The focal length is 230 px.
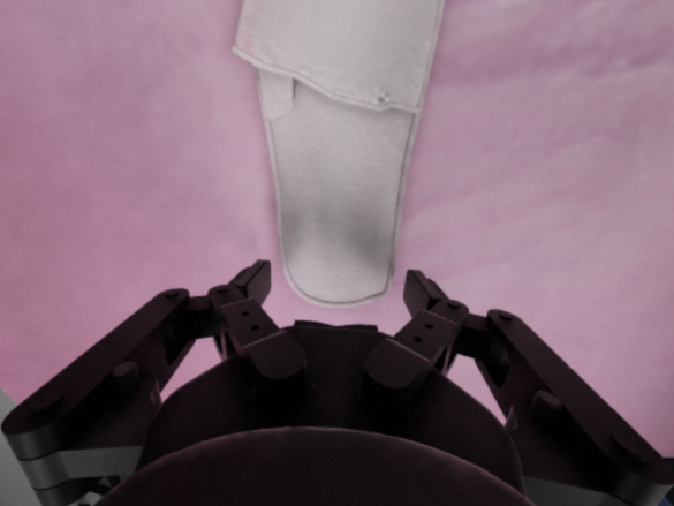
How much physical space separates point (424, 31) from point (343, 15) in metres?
0.044

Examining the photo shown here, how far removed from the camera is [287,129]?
0.457 feet

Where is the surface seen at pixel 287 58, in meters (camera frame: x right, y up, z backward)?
(-0.026, 0.102, -0.117)

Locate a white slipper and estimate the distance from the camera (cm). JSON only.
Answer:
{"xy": [335, 239], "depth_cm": 15.7}

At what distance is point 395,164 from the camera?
0.474 feet

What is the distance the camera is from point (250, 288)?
11.4 cm

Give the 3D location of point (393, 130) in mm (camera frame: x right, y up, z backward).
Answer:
(34, 75, -139)

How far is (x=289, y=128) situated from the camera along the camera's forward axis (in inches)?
5.48

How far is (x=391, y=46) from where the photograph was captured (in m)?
0.120

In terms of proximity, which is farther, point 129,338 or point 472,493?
point 129,338

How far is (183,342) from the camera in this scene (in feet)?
0.319

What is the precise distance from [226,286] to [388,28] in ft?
0.501

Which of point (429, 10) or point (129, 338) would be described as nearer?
point (129, 338)

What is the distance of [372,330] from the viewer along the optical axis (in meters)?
0.085

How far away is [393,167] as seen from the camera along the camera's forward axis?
14.5cm

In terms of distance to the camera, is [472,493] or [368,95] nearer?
[472,493]

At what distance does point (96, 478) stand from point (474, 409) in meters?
0.093

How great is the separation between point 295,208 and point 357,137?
0.059m
